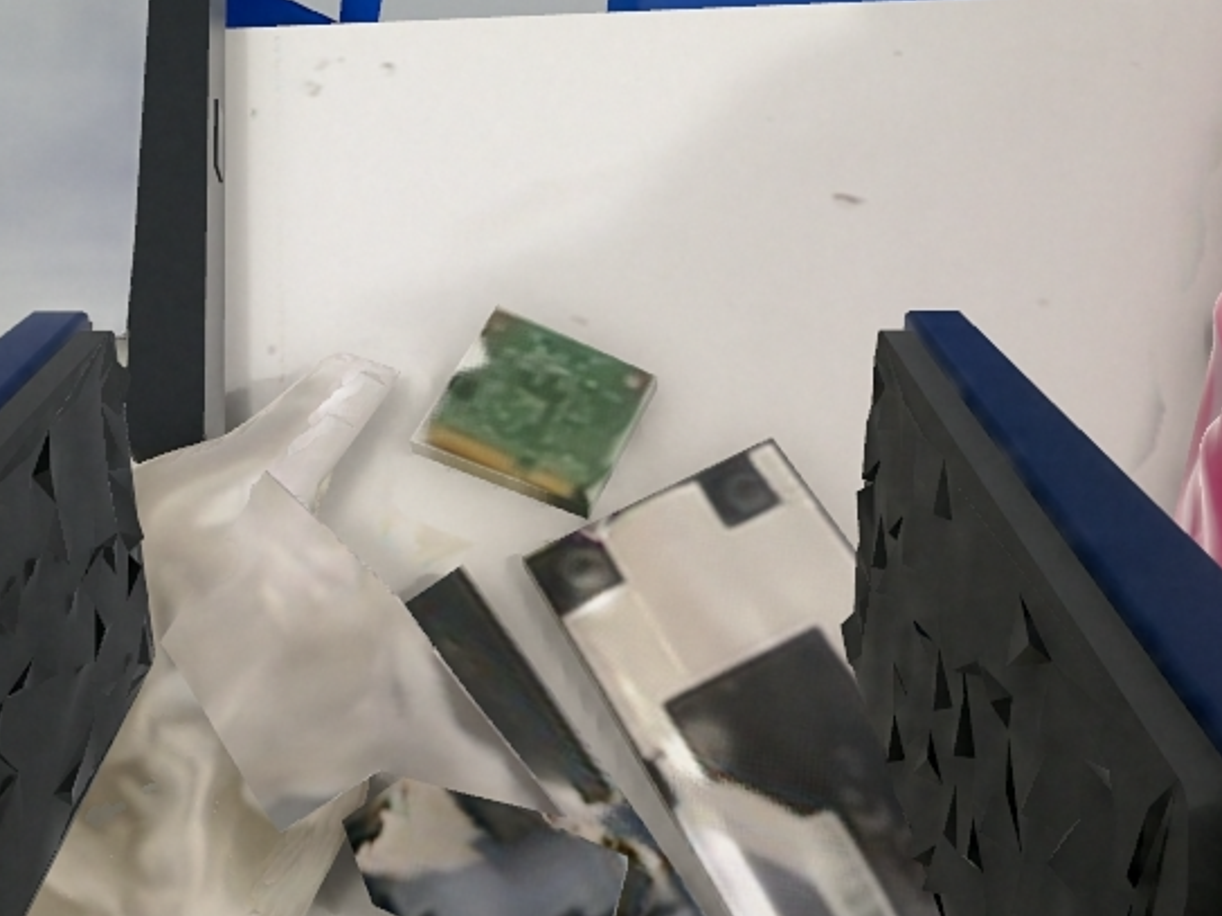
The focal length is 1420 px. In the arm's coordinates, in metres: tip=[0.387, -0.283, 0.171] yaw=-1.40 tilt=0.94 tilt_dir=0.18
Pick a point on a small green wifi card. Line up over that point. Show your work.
Small green wifi card: at (523, 421)
Going straight down, the gripper lands at: (534, 838)
Offset right in the picture ≈ -0.002 m
Offset up in the picture ≈ 0.063 m
Picture right, in the arm's axes = (cos(yaw), sin(yaw)) = (cos(-1.40), sin(-1.40)) = (0.170, -0.985)
Picture up, in the arm's axes = (-sin(yaw), cos(yaw)) = (0.985, 0.170)
Move = offset right · picture right + offset up · picture up = -0.002 · (0.170, -0.985) + 0.063 · (0.985, 0.170) = (0.062, 0.013) m
Target = tip + move = (0.387, -0.283) + (0.062, 0.013) = (0.449, -0.270) m
Length of the move = √(0.062² + 0.013²) = 0.063 m
Lined up before the move (within 0.02 m)? 0.063 ≥ 0.02, so no
